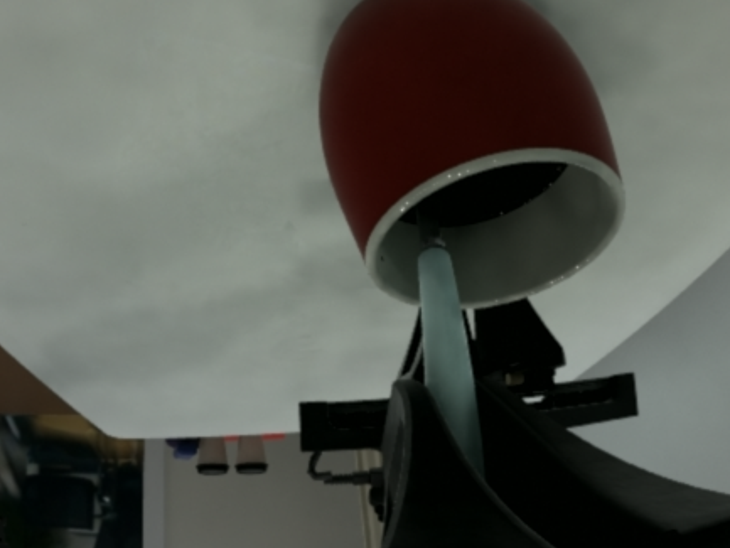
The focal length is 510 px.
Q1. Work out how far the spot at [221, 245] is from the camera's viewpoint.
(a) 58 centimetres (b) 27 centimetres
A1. b

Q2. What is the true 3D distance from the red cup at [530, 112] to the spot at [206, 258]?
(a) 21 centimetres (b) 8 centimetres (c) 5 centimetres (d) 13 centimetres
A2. a

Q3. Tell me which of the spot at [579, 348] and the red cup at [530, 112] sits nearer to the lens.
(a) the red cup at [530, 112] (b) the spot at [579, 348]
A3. a

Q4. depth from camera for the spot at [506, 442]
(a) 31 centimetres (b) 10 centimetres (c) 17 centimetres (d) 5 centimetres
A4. b

